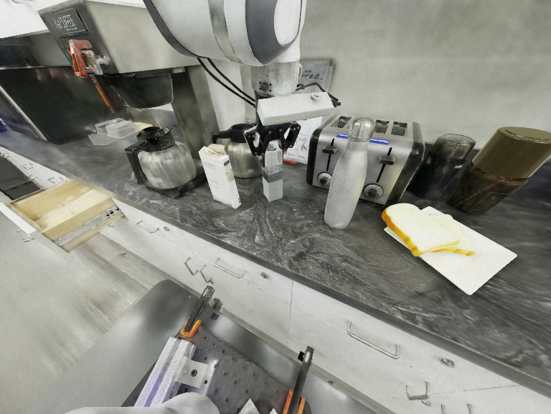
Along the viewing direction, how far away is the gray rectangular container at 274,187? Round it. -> About 51 cm.
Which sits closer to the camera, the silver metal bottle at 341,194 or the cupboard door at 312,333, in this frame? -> The silver metal bottle.
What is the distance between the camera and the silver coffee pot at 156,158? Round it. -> About 55 cm.
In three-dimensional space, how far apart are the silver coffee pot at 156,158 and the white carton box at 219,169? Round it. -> About 25 cm.
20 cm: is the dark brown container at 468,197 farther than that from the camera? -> Yes.
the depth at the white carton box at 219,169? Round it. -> About 46 cm.
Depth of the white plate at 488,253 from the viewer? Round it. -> About 39 cm.
